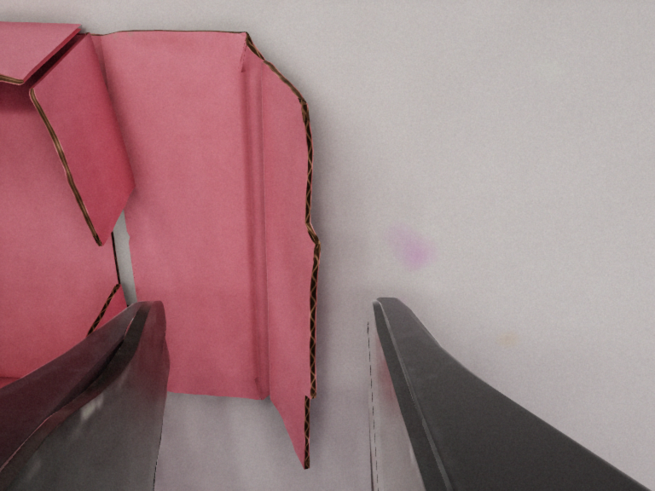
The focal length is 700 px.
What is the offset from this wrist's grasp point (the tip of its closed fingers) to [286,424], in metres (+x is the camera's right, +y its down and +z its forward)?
(0.000, 0.012, 0.025)

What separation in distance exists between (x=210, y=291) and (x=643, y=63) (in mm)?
88

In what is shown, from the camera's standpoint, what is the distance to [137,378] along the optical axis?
9.2 cm

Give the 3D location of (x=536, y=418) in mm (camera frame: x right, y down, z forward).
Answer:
(21, 17, 69)

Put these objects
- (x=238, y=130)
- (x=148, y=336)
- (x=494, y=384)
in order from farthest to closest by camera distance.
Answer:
(x=494, y=384) > (x=238, y=130) > (x=148, y=336)

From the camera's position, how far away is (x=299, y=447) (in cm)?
13.3

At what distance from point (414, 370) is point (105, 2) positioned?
7.8 cm

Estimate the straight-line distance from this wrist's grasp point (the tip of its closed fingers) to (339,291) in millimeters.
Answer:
31

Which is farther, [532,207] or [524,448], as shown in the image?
[532,207]

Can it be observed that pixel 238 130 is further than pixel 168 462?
No

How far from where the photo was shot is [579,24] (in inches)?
4.33

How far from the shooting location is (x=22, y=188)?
13.1 centimetres

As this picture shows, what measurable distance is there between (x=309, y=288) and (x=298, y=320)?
0.012m

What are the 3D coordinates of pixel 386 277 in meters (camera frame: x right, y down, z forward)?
(0.012, 0.006, 0.138)

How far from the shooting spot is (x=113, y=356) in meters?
0.089

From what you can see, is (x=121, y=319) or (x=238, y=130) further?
(x=238, y=130)

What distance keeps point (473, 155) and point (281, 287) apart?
4.1 cm

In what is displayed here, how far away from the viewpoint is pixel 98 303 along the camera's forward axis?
144 mm

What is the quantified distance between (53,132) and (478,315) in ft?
0.282

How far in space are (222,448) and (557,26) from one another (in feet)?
0.385

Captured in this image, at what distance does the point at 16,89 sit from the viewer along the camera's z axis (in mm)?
121

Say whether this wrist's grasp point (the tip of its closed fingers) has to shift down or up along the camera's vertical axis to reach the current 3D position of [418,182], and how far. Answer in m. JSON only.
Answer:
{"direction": "up", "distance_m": 0.035}

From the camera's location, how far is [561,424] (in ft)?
0.508

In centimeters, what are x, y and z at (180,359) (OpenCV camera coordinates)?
(-3.1, 2.4, 15.0)

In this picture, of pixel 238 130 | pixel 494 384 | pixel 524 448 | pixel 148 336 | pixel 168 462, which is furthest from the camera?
pixel 168 462

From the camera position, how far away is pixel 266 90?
11.3cm

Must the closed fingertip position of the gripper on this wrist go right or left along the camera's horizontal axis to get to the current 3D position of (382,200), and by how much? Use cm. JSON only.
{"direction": "right", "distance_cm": 1.9}
